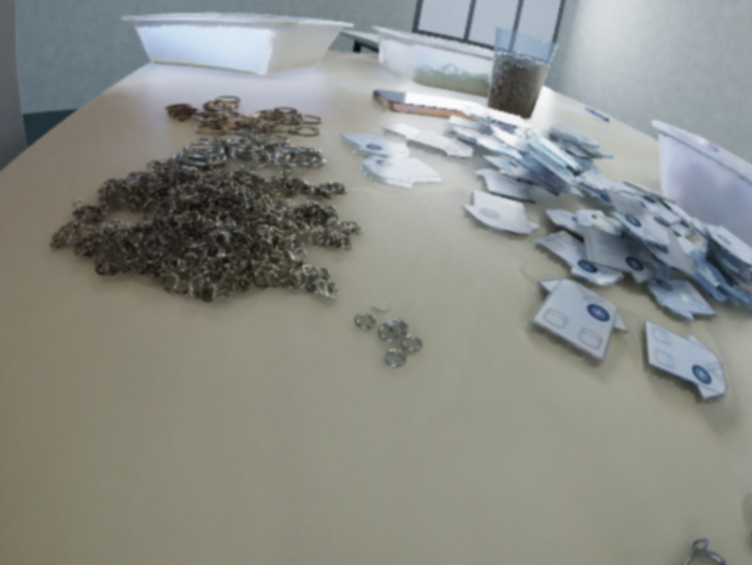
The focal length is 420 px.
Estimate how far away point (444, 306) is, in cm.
16.3
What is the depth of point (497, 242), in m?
0.216
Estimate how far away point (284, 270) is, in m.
0.161
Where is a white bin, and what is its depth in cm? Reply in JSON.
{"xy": [163, 46], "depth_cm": 55.5}
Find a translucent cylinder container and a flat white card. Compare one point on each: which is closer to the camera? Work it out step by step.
Translucent cylinder container: pixel (530, 64), depth ≈ 50.9 cm
Flat white card: pixel (460, 150), depth ≈ 33.5 cm
Compare the depths: 33.5 < 50.9
Closer to the camera: flat white card
